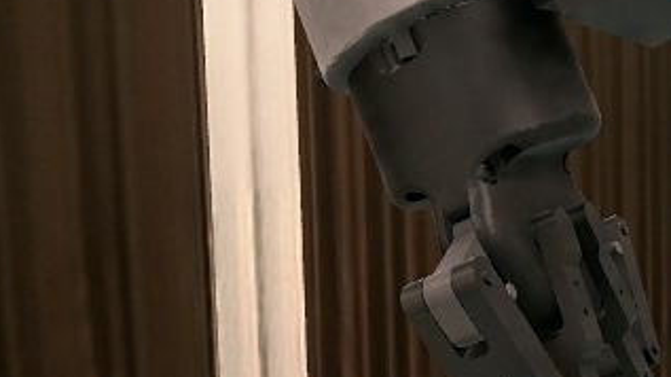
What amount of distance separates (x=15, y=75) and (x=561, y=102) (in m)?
0.489

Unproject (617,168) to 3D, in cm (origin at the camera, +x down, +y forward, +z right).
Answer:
(-2.5, 99.9, 35.0)

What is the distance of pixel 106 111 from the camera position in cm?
62.1

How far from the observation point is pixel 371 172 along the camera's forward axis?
0.743 meters

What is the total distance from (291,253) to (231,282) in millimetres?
49

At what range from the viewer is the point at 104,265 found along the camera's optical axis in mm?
629

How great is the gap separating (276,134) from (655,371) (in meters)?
0.643

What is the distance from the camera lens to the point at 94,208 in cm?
62.6

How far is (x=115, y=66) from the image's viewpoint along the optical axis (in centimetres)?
62.0

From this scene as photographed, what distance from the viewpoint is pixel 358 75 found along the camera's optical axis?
10.39 inches

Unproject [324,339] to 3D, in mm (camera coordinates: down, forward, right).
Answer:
(124, 680, -8)

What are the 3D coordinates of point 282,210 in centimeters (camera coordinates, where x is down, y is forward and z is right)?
(1.7, 62.8, -3.9)

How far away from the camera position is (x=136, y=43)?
2.022ft

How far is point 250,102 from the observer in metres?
0.616

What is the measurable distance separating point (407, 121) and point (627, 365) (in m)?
0.110

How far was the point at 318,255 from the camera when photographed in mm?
671
